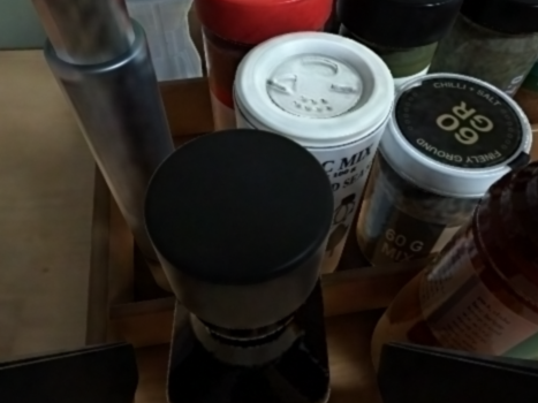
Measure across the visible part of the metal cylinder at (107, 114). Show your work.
Actual size ≈ 2.4 cm
Endpoints: (79, 126), (160, 93)
Apparent size = √((160 − 79)² + (126 − 93)²) = 87 px
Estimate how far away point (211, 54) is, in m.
0.179
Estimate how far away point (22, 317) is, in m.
0.213
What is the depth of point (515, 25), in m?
0.172
